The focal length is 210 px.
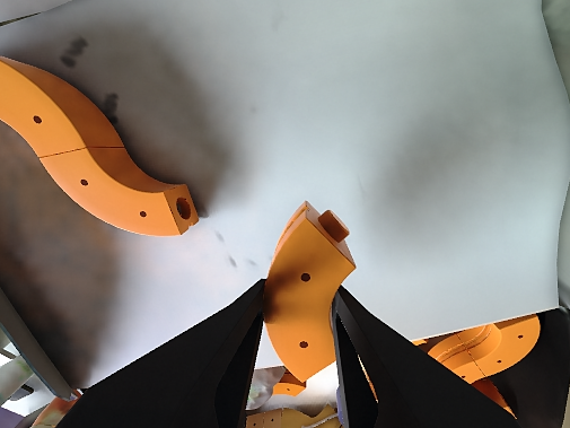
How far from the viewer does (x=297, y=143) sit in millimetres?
171

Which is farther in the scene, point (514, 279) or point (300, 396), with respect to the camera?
point (300, 396)

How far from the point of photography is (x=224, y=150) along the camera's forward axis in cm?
18.2

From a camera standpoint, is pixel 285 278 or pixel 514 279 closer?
pixel 285 278

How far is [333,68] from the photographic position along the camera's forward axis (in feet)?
0.55

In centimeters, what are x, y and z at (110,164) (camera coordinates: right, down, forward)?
(-11.9, -3.4, 15.8)

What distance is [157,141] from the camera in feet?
0.60

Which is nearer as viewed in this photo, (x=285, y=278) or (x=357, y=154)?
(x=285, y=278)

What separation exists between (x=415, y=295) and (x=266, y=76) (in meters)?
0.22

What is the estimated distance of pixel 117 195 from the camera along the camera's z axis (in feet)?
0.51

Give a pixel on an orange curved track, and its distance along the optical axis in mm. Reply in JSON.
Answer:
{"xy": [310, 274], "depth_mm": 95}

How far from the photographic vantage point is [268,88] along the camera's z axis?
17.4cm

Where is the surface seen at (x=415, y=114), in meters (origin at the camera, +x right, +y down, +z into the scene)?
(0.100, -0.074, 0.154)

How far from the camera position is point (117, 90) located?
17.3 centimetres

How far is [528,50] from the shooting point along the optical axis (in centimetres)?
14.6

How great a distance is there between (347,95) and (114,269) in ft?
0.85

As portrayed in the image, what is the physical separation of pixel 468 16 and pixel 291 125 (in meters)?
0.15

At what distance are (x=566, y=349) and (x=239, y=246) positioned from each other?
0.31 meters
